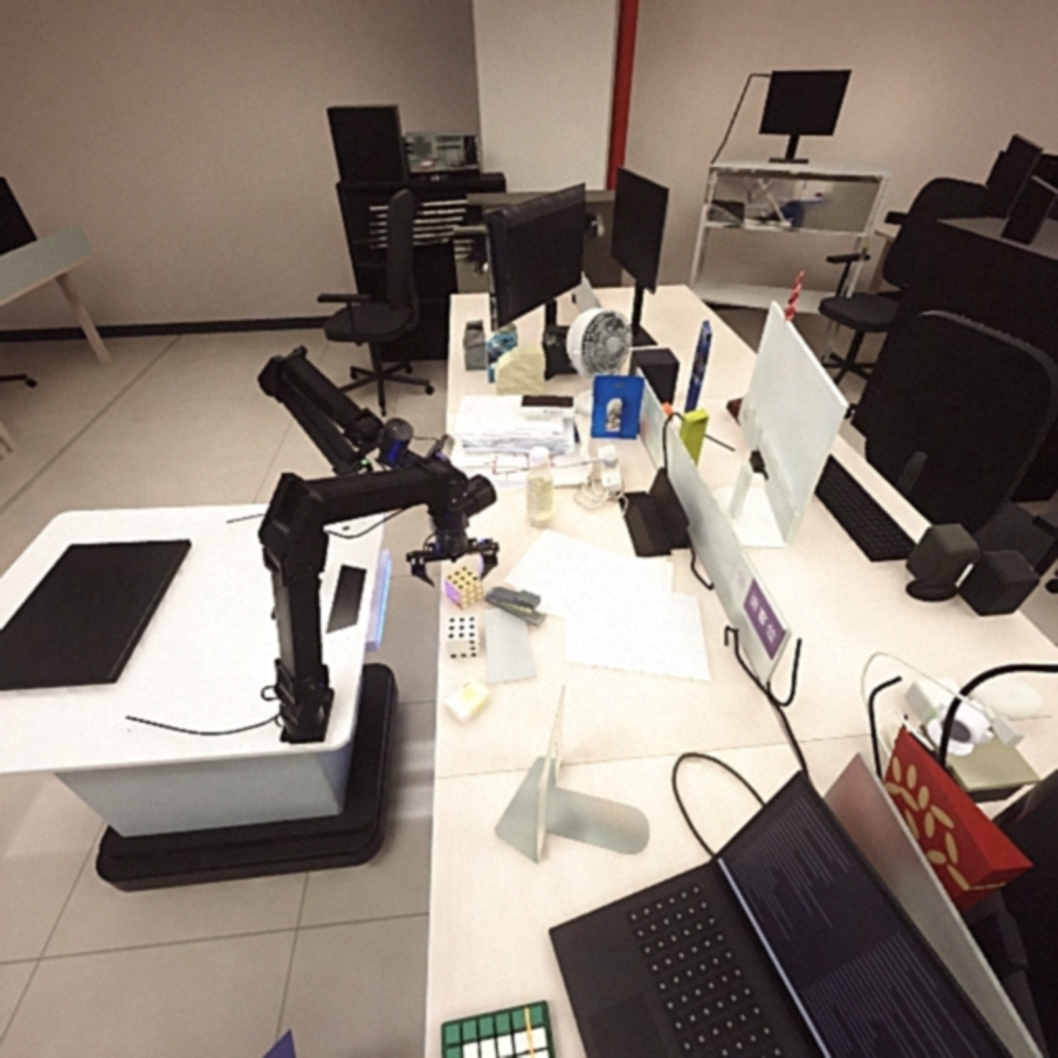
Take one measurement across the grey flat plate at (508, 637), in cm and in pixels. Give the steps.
Physical size ~ 8.3 cm
Edge pixels: (486, 647), (528, 641)
Size in the image = sqrt((528 - 486)**2 + (647 - 641)**2) = 42 px
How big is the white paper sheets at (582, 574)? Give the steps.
Physical size ~ 29.5 cm
Edge pixels: (525, 552), (647, 600)
Size in the image = sqrt((647 - 525)**2 + (600 - 552)**2) = 131 px
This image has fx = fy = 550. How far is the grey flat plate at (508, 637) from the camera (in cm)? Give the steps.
Depth = focal length * physical size / size in the image = 550 * 8.3 / 42 = 108.7 cm
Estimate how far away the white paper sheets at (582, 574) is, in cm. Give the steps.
Depth = focal length * physical size / size in the image = 550 * 29.5 / 131 = 123.9 cm
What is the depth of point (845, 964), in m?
0.575
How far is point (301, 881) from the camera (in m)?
1.421
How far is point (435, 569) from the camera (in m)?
2.294
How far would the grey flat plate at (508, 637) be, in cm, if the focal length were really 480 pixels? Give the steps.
Depth = focal length * physical size / size in the image = 480 * 8.3 / 42 = 94.9 cm
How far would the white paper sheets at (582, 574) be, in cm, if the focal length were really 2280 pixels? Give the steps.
Depth = focal length * physical size / size in the image = 2280 * 29.5 / 131 = 513.4 cm
